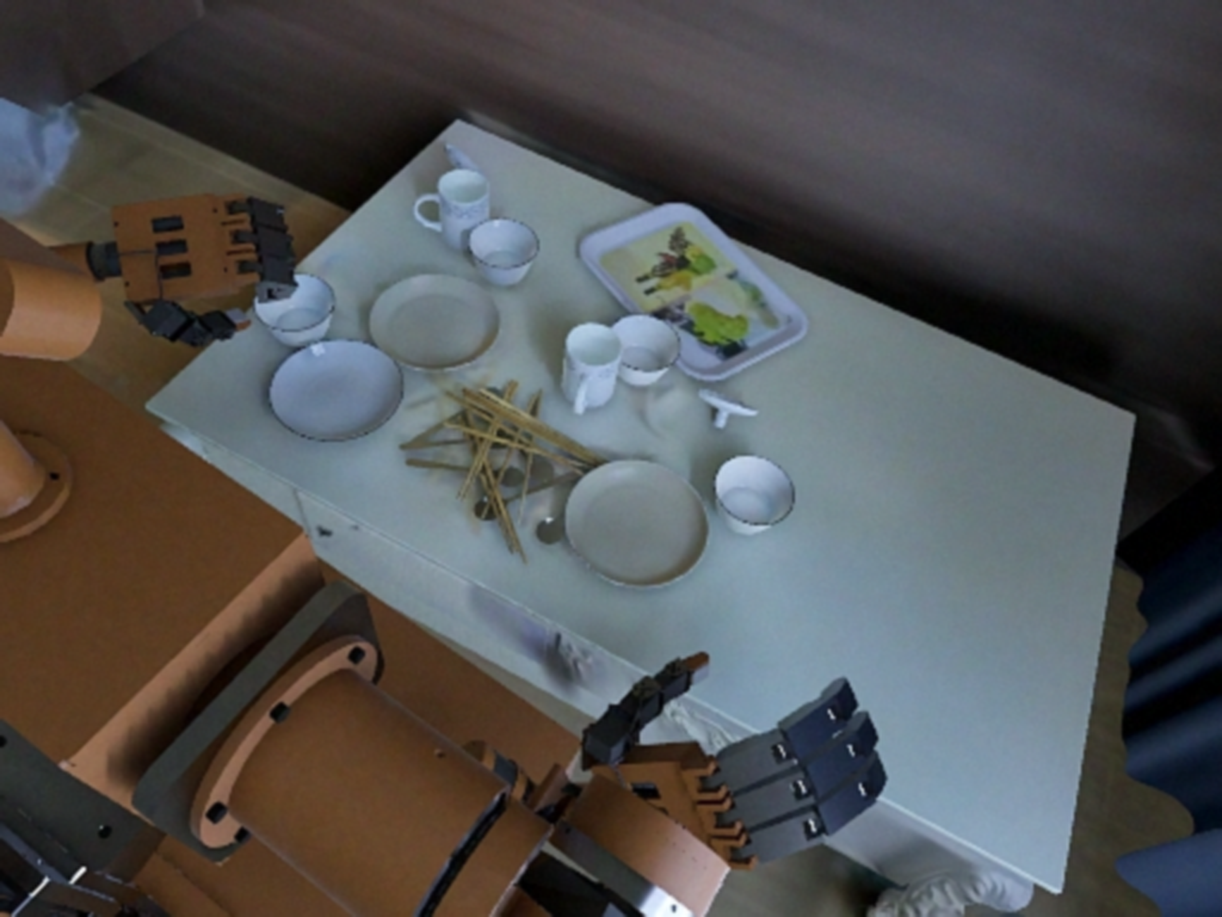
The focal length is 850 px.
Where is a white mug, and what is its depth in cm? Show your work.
Location: (471, 208)
Edge pixels: (436, 229), (479, 174)
Size in pixels = sqrt((479 - 436)**2 + (229 - 174)**2) = 70 px
Actual size ~ 11.3 cm
Distance = focal length * actual size / size in pixels = 850 * 11.3 / 70 = 137.2 cm
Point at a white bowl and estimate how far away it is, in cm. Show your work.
Location: (516, 249)
Edge pixels: (470, 251), (537, 251)
Size in pixels = 537 - 470 = 67 px
Actual size ~ 10.7 cm
Distance = focal length * actual size / size in pixels = 850 * 10.7 / 67 = 135.7 cm
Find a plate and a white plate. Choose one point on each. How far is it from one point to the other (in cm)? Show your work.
Plate: at (621, 521), depth ~ 115.7 cm
White plate: at (363, 388), depth ~ 122.6 cm
Difference across the image ~ 41.5 cm
Depth difference = 122.6 - 115.7 = 6.9 cm
Straight-line distance = sqrt(difference across the image**2 + depth difference**2) = sqrt(41.5**2 + 6.9**2) = 42.1 cm
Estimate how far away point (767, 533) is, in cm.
117.9
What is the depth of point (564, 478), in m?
1.182
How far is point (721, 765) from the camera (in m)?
0.778
